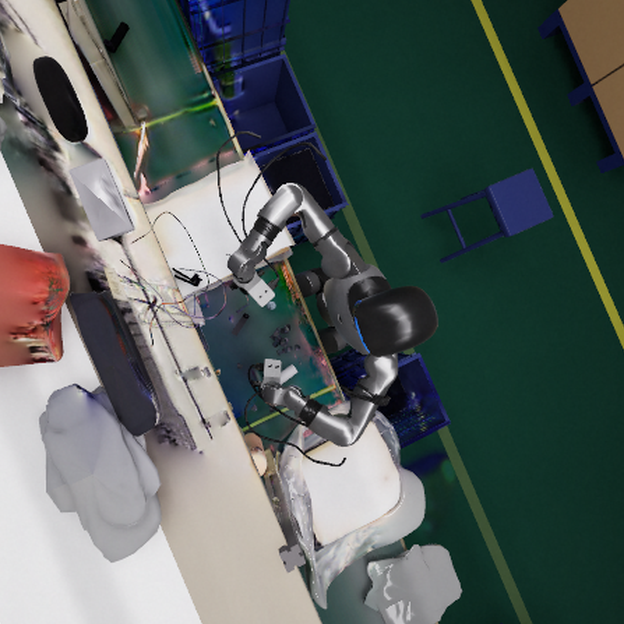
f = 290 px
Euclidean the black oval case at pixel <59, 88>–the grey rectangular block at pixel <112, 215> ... 24.3 centimeters
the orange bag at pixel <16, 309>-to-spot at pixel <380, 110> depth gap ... 160.2 centimeters
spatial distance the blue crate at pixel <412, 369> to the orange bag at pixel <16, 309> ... 144.2 centimeters
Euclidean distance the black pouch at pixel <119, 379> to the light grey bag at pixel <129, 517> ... 21.4 centimeters
